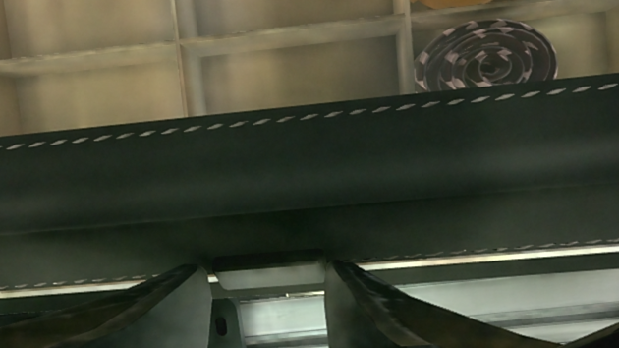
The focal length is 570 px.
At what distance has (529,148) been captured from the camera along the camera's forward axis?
4.10 inches

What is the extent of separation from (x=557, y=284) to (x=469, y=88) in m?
0.241

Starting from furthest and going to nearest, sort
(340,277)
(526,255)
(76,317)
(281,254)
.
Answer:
1. (526,255)
2. (281,254)
3. (340,277)
4. (76,317)

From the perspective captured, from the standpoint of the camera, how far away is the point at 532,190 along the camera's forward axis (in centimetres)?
10.1

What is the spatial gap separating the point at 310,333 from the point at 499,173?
0.811 ft

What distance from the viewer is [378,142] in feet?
0.354

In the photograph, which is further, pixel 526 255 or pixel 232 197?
pixel 526 255

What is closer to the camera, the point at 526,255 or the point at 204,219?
the point at 204,219

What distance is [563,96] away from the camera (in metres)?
0.109

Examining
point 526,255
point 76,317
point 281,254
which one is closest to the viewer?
point 76,317

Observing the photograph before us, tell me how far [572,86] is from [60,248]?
104 mm

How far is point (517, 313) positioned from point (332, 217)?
25.5cm

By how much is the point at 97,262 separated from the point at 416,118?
7.2cm

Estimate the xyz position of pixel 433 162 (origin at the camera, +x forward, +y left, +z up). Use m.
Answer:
(0.104, -0.023, 0.002)

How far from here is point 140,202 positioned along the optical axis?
106 mm

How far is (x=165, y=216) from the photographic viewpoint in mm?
104

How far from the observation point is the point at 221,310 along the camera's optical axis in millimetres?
307

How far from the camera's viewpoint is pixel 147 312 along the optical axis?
0.068 m

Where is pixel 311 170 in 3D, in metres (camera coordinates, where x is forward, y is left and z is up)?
(0.106, 0.000, 0.001)

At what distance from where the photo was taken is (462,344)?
5.2 centimetres

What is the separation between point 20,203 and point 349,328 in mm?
69

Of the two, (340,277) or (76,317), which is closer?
(76,317)

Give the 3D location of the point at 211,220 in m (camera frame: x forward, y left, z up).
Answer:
(0.104, 0.018, -0.009)
